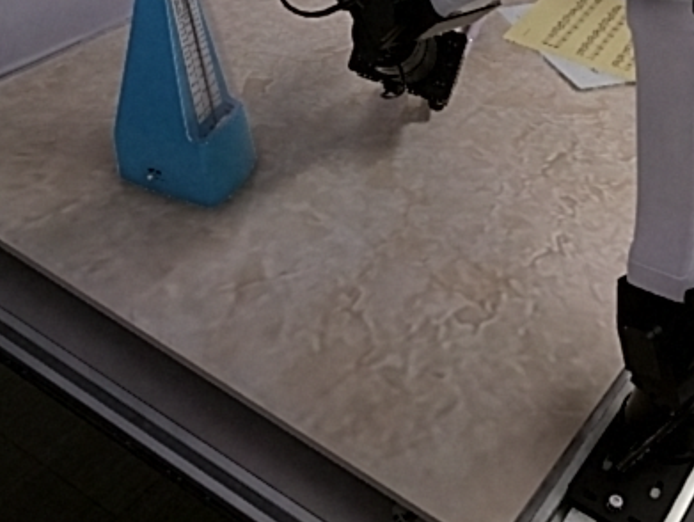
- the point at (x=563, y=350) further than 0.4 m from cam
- yep
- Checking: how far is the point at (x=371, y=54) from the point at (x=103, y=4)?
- 0.484 m
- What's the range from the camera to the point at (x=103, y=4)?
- 1.095 m
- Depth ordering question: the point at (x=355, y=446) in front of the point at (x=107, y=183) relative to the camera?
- yep
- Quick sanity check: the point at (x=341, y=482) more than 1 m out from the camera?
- nope
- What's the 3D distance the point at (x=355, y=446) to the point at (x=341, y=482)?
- 0.046 m
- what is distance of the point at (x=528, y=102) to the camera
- 1.007 m
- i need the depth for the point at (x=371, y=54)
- 0.740 m
